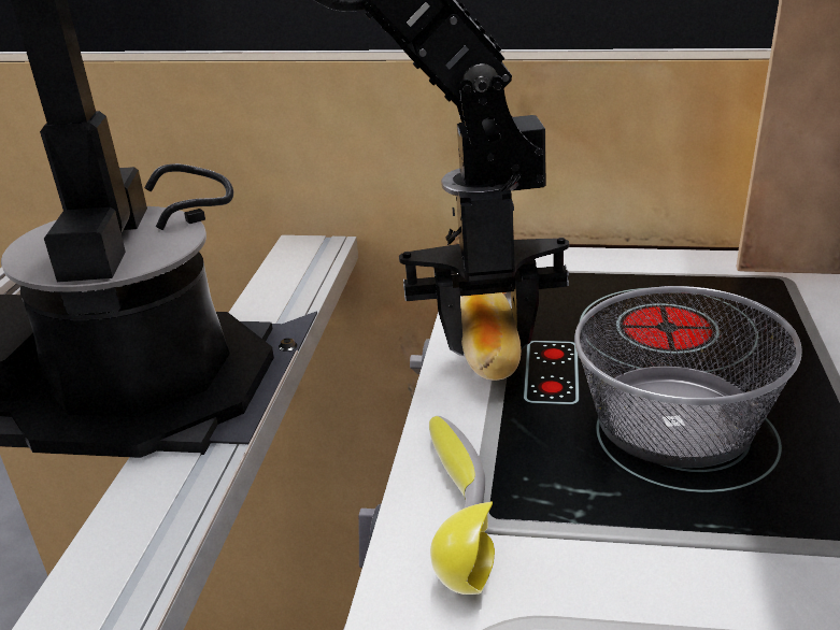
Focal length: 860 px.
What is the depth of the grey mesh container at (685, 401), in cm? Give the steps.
True span ≈ 10.1 cm
Edges: (586, 376), (790, 376)
Span in the image = 790 − 586 = 204 px
Depth = focal length × true span ÷ span in the image = 860 × 10.1 ÷ 204 = 42.6 cm
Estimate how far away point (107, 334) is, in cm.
46.7
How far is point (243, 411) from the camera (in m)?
0.51
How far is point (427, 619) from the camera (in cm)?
38.0
